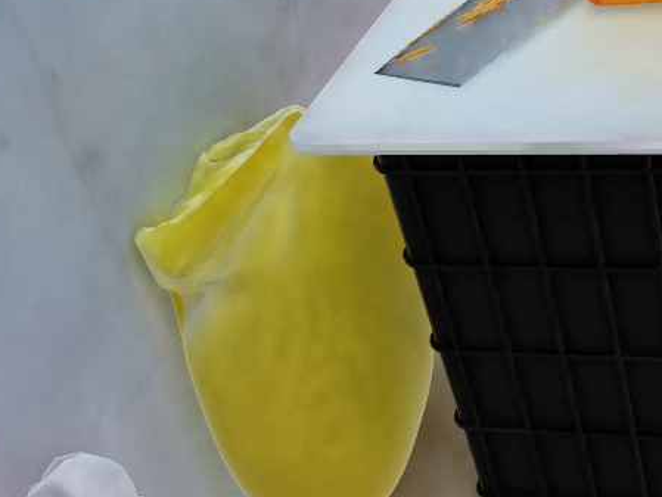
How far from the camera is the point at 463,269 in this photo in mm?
970

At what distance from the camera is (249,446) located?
3.407 feet

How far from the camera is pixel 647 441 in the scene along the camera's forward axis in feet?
3.357

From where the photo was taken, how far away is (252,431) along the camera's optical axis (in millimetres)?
1027

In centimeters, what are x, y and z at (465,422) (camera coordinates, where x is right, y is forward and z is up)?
(12.9, 108.9, -16.7)

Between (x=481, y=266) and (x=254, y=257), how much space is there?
19.5cm

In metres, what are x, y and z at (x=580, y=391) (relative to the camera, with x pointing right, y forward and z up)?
(0.223, 1.015, -0.128)

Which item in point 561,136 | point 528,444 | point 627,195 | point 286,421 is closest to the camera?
point 561,136

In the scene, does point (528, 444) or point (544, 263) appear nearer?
point (544, 263)

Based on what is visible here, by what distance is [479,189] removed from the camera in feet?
3.026

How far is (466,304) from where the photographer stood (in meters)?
1.000

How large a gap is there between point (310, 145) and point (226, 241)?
0.200m

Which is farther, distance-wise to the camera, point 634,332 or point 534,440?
point 534,440

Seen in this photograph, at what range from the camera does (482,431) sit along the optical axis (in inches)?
42.60

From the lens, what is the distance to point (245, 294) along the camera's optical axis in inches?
38.94

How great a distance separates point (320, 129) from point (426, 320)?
396 millimetres

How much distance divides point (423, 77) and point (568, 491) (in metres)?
0.448
